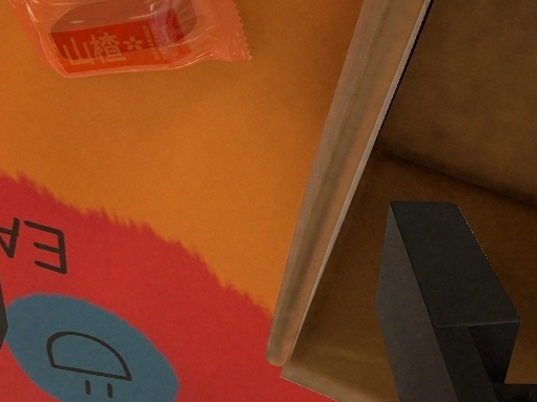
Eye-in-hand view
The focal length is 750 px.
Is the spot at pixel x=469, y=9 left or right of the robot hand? Right.
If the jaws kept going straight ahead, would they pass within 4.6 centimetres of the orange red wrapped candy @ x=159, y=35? Yes.
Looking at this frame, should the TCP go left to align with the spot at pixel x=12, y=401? Yes.
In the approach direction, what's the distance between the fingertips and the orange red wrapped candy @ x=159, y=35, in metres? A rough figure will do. 0.14 metres.
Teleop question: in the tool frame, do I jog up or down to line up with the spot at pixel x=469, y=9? Down.
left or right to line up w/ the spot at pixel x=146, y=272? Left.
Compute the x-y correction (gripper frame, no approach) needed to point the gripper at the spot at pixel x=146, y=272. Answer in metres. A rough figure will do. 0.03 metres to the left; 0.15 metres down.
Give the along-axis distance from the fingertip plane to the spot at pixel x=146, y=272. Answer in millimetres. 183 millimetres.
